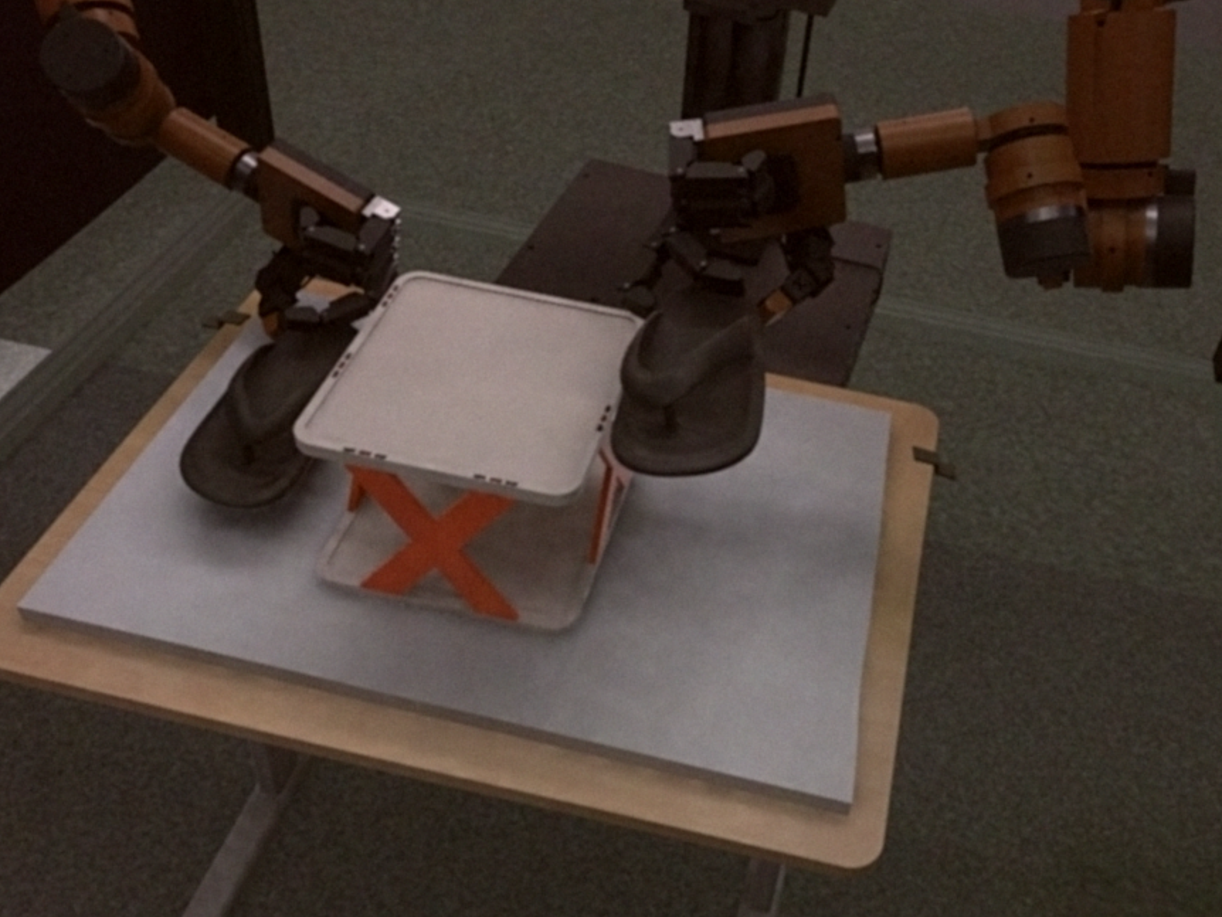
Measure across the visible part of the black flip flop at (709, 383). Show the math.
Actual size ≈ 12.1 cm
Edge pixels: (619, 371), (765, 392)
Size in the image = √((765 − 619)² + (392 − 371)²) = 148 px
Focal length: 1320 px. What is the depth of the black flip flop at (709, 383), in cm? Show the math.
Distance from the camera = focal length × actual size ÷ size in the image = 1320 × 12.1 ÷ 148 = 107.9 cm
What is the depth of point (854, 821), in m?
1.08
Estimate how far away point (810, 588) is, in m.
1.24
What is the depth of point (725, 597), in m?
1.22
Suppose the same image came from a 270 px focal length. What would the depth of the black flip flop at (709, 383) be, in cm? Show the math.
Distance from the camera = focal length × actual size ÷ size in the image = 270 × 12.1 ÷ 148 = 22.1 cm
